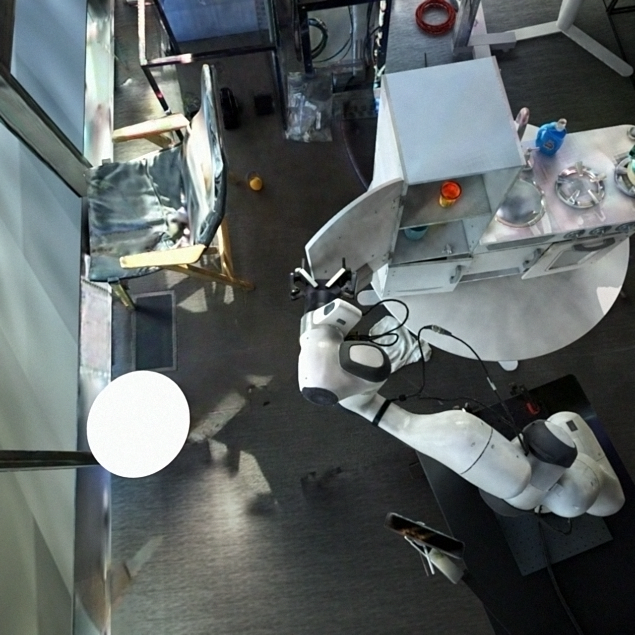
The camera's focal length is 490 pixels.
1. distance camera the spot at (273, 20)
Use feet. A rough figure will do. Digits only.
8
2. Q: distance between the lounge chair at (155, 213) and the spot at (216, 189) in feet? A rough figure will do. Digits only.
2
3. At what distance from the camera does the lounge chair at (155, 213) appear in feet? A rough figure will do. Digits only.
8
4. Check whether the distance from the camera to the spot at (216, 189) is below 9.2 feet. (yes/no)
Yes.
5. The spot at (273, 20) from the spot at (331, 28), distance in feet? A rough figure will do. Digits only.
1
